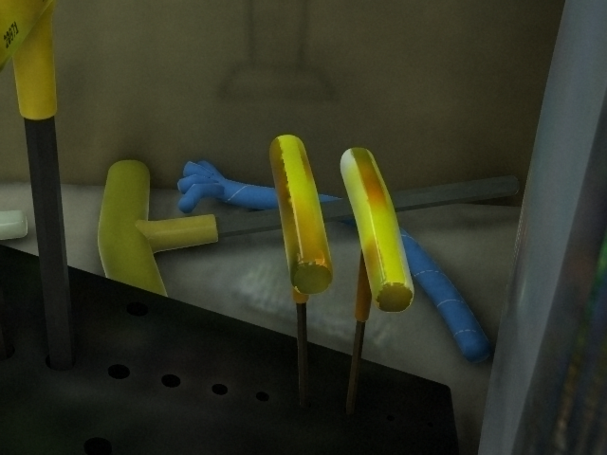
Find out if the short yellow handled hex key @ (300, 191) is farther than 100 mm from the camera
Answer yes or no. yes
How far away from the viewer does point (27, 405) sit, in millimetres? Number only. 329
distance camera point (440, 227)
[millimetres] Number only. 506
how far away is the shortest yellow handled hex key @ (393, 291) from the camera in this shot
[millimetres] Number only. 279
